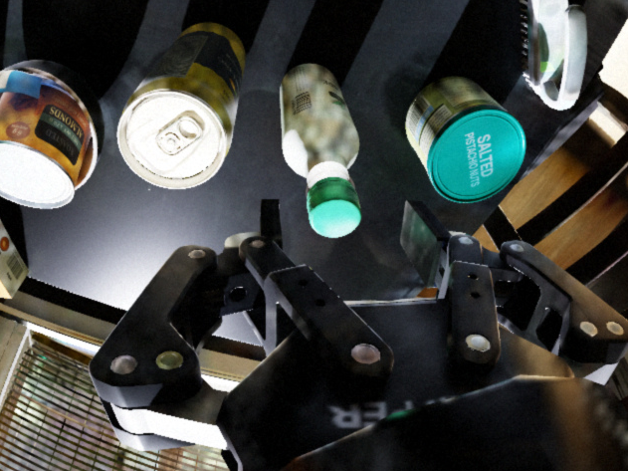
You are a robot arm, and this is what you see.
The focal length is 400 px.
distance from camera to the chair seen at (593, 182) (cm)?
Approx. 63.5 centimeters
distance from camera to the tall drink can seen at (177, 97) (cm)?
Approx. 16.3 centimeters
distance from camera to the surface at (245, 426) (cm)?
Approx. 6.7 centimeters
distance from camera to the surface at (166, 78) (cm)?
Approx. 16.5 centimeters
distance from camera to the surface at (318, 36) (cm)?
Approx. 28.1 centimeters
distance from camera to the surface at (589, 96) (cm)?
Approx. 64.0 centimeters
